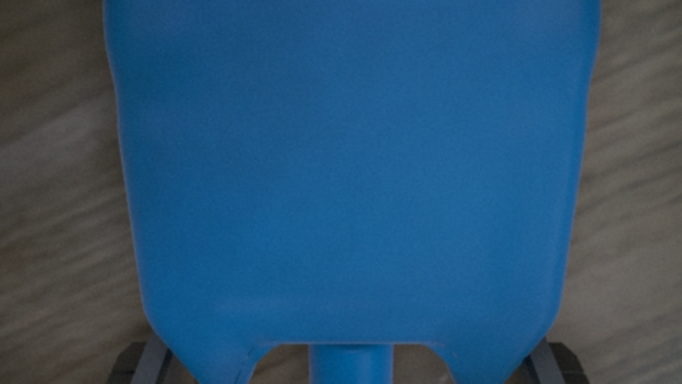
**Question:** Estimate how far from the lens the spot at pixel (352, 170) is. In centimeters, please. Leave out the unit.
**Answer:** 13.6

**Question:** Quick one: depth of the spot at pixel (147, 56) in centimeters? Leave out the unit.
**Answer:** 12.6

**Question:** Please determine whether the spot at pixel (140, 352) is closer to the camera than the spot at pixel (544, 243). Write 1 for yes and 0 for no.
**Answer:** 0

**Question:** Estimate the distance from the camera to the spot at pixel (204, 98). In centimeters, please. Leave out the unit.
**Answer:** 13.0

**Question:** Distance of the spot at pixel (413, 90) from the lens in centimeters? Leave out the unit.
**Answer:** 12.9

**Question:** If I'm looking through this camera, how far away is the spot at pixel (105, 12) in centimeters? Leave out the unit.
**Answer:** 12.5

